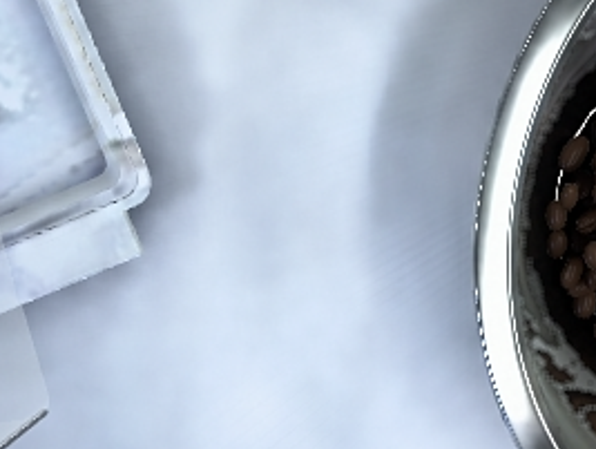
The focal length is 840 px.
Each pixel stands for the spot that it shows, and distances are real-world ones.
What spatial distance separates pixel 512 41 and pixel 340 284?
91 millimetres

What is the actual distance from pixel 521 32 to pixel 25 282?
165mm

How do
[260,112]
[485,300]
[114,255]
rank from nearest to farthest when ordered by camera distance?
[485,300], [114,255], [260,112]

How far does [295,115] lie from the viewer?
0.255m

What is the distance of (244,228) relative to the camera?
0.841 ft

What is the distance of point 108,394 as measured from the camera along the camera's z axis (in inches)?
10.08

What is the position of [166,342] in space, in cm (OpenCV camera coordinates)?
(-4.1, 3.7, 25.7)

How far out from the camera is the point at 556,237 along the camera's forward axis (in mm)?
265

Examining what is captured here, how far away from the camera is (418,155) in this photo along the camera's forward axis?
262 millimetres

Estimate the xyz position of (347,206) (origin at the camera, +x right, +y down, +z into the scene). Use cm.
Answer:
(1.5, -0.5, 26.0)

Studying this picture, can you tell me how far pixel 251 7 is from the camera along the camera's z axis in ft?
0.816

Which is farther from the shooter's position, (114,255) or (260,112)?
(260,112)

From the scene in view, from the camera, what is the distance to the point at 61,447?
10.07 inches

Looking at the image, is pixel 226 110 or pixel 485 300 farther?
pixel 226 110

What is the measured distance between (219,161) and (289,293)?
46 millimetres

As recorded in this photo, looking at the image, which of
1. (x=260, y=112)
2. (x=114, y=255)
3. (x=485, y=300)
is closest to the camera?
(x=485, y=300)

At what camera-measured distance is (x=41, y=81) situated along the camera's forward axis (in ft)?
0.786

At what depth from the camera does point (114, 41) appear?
0.244 meters

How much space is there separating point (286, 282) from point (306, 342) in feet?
0.067

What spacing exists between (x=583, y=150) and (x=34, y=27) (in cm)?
16.8

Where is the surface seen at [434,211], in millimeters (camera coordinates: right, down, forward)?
(42, -4, 265)

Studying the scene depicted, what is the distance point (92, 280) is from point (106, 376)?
0.030 metres
